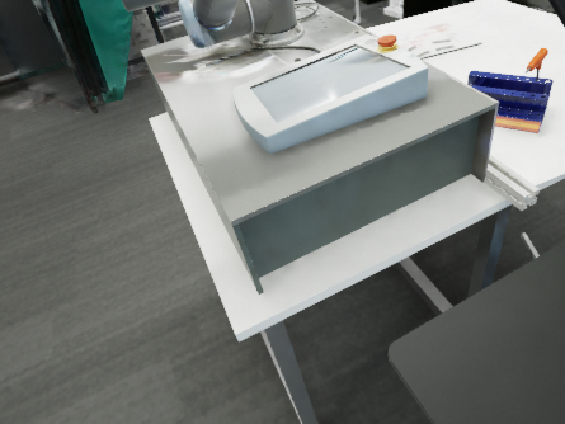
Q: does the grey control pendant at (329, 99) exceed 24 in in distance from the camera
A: Yes.
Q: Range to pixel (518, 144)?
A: 36.8 in.
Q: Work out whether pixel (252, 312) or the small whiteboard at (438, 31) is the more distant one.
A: The small whiteboard at (438, 31).
